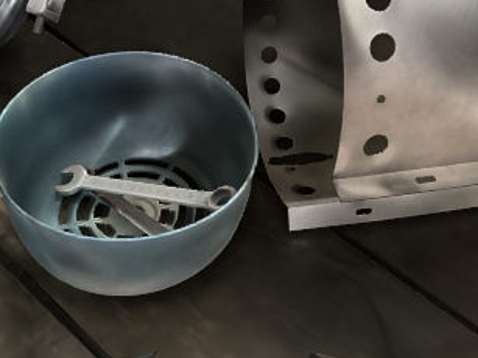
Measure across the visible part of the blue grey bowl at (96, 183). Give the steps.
Physical span ≈ 13.8 cm
Endpoints: (9, 216), (255, 124)
Span in the image = √((255 − 9)² + (216 − 124)²) = 263 px
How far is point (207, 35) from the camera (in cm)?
50.2
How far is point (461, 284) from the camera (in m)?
0.360
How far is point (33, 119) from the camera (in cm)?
36.8
